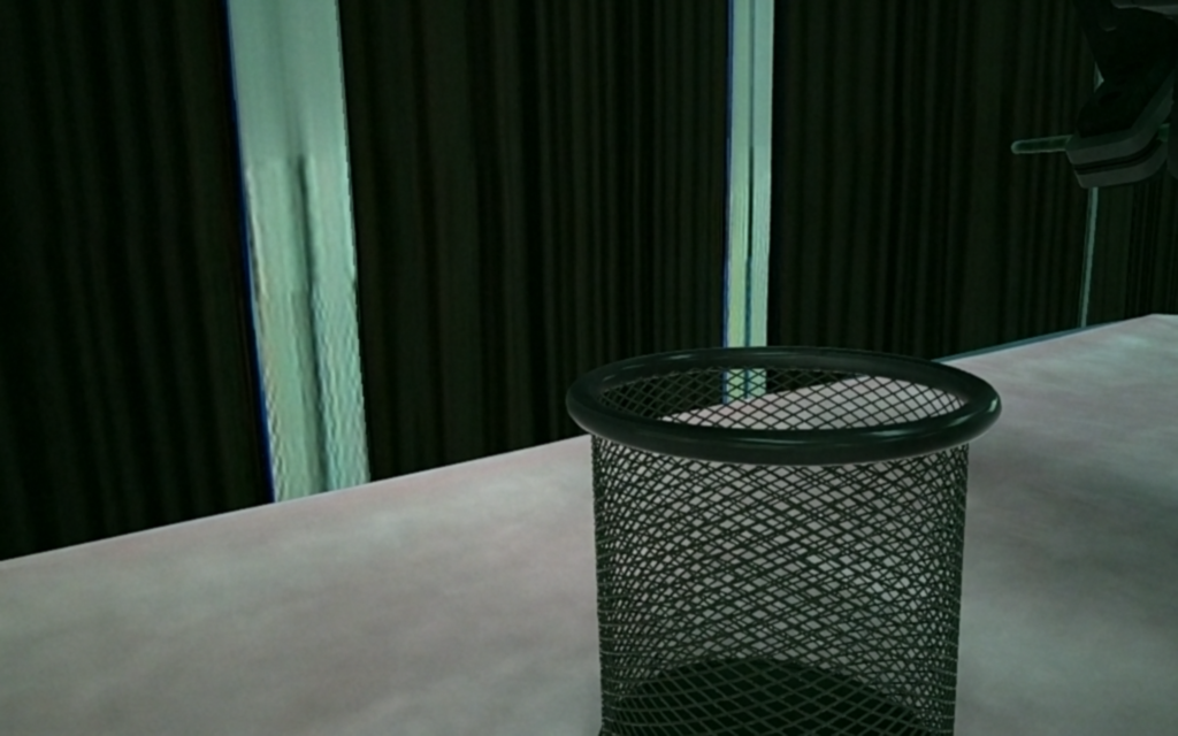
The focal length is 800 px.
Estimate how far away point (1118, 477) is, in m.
0.38
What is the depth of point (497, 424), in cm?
74.1
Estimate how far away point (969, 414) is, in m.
0.14
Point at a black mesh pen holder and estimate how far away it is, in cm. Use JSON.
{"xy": [737, 700], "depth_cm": 21.5}
